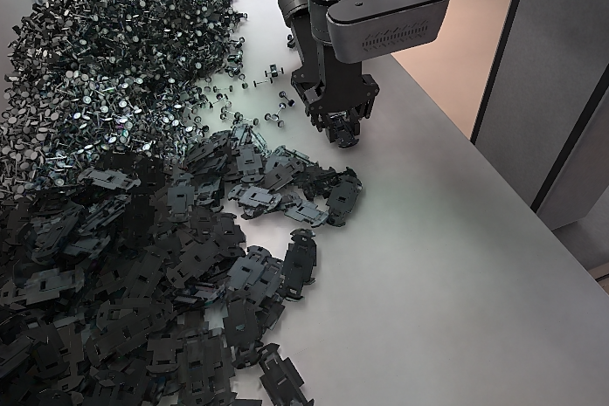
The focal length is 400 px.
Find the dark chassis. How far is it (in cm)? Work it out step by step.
Pixel: (346, 206)
Edge pixels: (329, 195), (353, 206)
Size in pixels = sqrt((353 - 329)^2 + (206 - 195)^2) = 26 px
Real size ≈ 3.0 cm
Distance from the camera = focal length * real size / size in pixels = 400 * 3.0 / 26 = 46.2 cm
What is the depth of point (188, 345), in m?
0.354
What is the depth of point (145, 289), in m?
0.386
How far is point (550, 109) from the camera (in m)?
0.659
